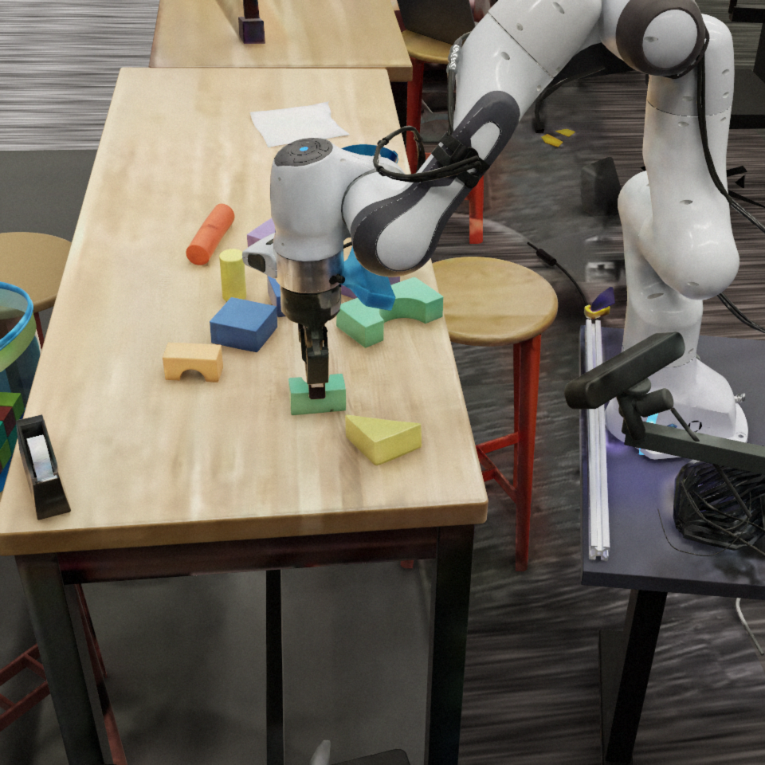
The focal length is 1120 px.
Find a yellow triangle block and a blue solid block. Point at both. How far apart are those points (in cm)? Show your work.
Yellow triangle block: pixel (382, 437), depth ≈ 146.2 cm
Blue solid block: pixel (247, 323), depth ≈ 165.8 cm
Gap in the image plane ≈ 27.4 cm
Depth gap = 165.8 - 146.2 = 19.6 cm
Total distance = sqrt(gap in the image plane^2 + depth gap^2) = sqrt(27.4^2 + 19.6^2) = 33.7 cm
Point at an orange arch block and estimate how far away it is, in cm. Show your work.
Pixel: (198, 353)
Edge pixels: (162, 360), (223, 363)
Span in pixels = sqrt((223 - 162)^2 + (363 - 360)^2) = 61 px
True span ≈ 8.4 cm
Depth = focal length * true span / span in pixels = 1120 * 8.4 / 61 = 154.2 cm
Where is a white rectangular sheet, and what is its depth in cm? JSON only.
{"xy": [321, 121], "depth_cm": 235.3}
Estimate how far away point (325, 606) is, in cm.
257.9
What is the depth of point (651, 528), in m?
1.571
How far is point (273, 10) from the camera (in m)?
2.891
